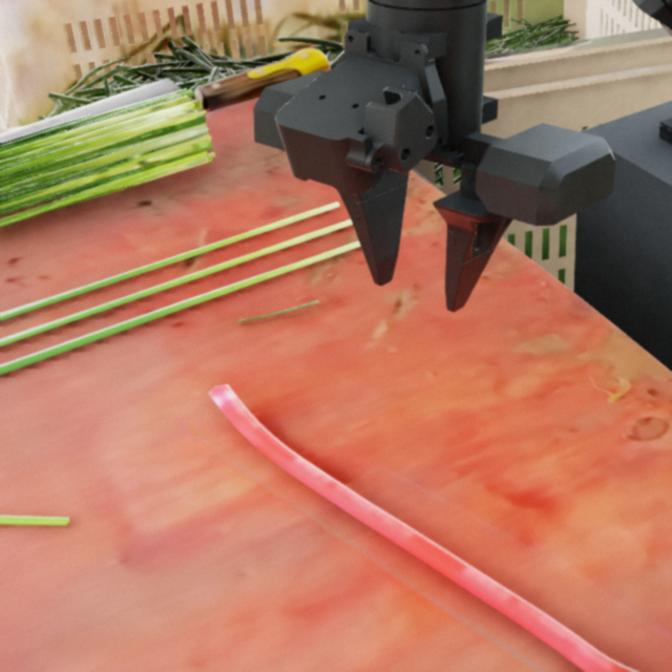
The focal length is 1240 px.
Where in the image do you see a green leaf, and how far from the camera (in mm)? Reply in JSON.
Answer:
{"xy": [22, 520], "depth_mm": 596}

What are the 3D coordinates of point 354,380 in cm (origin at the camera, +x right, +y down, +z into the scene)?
(1.0, 2.4, 66.8)

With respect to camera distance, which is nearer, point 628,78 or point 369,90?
point 369,90

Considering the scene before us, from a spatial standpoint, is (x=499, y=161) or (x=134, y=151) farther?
(x=134, y=151)

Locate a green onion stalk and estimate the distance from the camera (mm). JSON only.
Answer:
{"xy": [179, 280], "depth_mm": 756}

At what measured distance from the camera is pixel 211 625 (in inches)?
21.11

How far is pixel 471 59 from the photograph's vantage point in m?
0.575

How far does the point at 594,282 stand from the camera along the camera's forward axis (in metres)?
0.934

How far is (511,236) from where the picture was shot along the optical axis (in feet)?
3.771

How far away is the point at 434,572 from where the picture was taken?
1.805ft

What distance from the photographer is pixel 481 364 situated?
670mm

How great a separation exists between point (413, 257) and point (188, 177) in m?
0.196

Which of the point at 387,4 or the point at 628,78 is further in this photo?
the point at 628,78

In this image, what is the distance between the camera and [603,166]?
566 millimetres

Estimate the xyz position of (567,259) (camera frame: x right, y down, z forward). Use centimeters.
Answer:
(21.6, -7.1, 115.6)

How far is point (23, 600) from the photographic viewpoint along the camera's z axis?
0.558m

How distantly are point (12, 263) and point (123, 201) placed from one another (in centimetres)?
9.4

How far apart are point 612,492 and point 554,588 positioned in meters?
0.067

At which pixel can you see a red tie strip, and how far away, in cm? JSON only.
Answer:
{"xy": [351, 503], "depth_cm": 57.9}

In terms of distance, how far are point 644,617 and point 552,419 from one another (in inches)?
5.30
